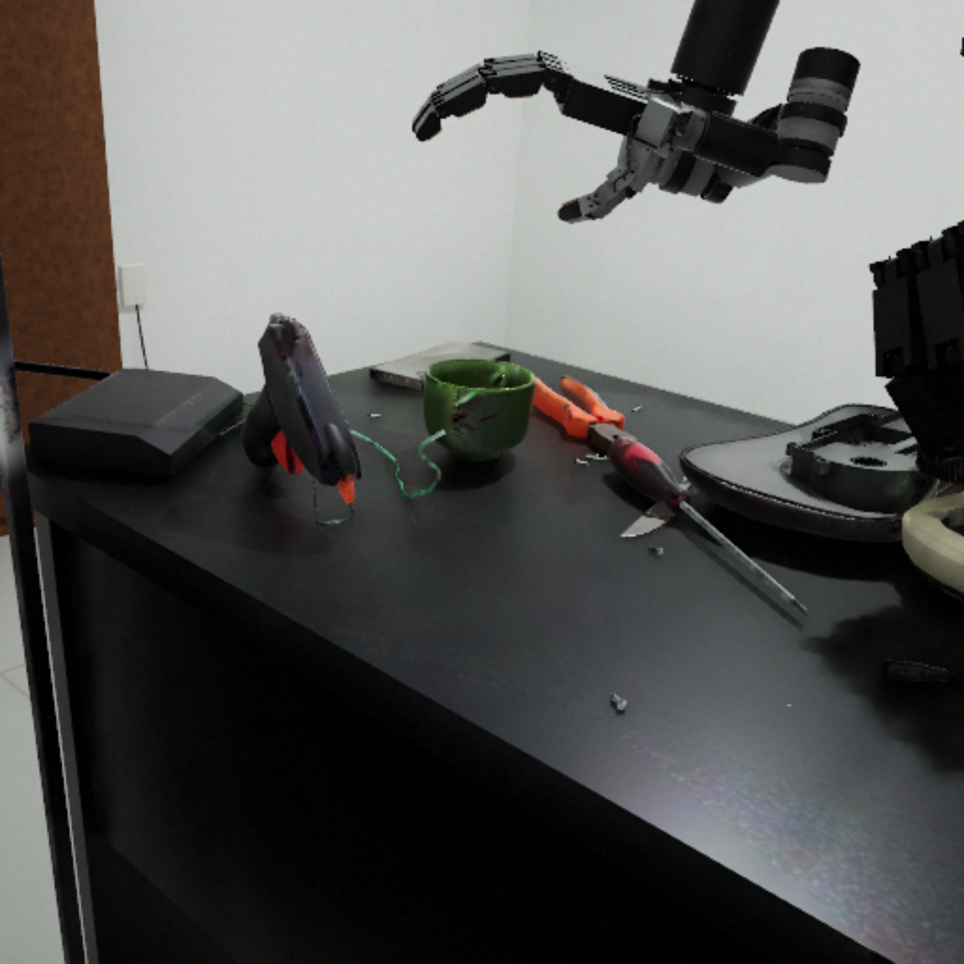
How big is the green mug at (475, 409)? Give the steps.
True size: about 9.0 cm
Opposite edges: (424, 409), (532, 409)
Size in pixels = 532 - 424 = 108 px
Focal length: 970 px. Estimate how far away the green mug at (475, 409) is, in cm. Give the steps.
Distance from the camera = focal length * true size / size in pixels = 970 * 9.0 / 108 = 80.8 cm
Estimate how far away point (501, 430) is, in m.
0.790
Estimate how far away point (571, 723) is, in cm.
48.7
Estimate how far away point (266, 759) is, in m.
0.683
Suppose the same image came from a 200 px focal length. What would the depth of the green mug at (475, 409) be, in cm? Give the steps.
Distance from the camera = focal length * true size / size in pixels = 200 * 9.0 / 108 = 16.7 cm
